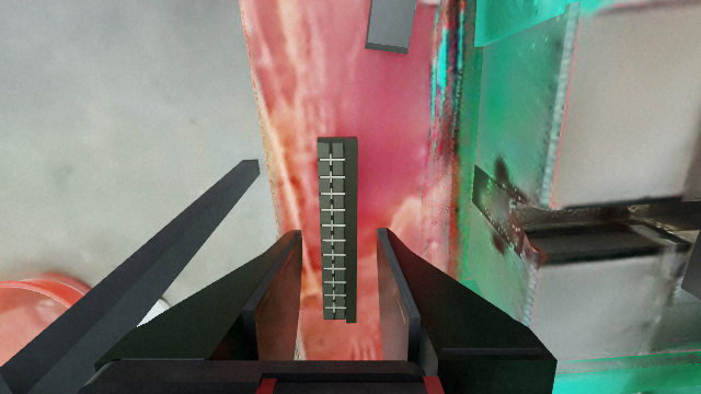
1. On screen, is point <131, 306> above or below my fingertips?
below
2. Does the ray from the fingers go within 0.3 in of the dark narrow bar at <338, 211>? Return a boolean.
false
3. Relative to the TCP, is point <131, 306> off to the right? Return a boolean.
false
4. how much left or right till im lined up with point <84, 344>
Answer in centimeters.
left: 22.0 cm
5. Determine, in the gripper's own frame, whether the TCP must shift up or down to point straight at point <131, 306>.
down
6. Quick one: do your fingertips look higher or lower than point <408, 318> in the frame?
higher
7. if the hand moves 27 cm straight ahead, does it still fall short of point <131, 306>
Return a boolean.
false
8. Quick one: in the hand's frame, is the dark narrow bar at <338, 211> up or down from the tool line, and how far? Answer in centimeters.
up: 1.8 cm
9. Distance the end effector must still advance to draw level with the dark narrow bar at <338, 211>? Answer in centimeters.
about 0.7 cm
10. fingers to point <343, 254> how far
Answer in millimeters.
about 10 mm
